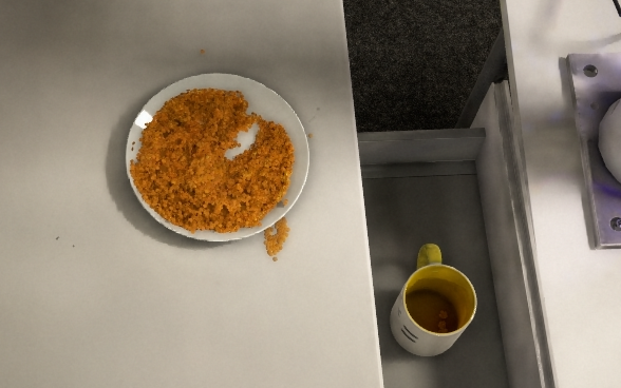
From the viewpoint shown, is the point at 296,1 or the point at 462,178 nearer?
the point at 296,1

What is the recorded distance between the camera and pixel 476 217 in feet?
4.545

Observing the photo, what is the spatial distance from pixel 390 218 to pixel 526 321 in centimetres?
23.0

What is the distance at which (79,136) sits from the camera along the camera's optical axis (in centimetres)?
116.8

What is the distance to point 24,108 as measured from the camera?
1175 mm

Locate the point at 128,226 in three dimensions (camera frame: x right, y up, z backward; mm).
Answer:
(-185, -33, -1135)

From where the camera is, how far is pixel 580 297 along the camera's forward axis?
130.8cm

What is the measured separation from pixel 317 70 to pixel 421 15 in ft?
3.711

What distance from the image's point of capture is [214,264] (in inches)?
44.41

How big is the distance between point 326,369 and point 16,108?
0.424 metres

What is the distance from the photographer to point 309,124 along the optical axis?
119.5cm

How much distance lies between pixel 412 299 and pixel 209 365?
0.329m

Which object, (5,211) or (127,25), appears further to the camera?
(127,25)

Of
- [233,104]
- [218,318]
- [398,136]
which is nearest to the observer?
[218,318]

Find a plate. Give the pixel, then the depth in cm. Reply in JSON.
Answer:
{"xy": [205, 105], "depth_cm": 118.4}

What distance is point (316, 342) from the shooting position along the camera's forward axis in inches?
43.58

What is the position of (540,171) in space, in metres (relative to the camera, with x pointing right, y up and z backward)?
(0.277, 0.027, -1.361)

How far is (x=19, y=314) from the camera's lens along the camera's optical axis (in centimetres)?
109.2
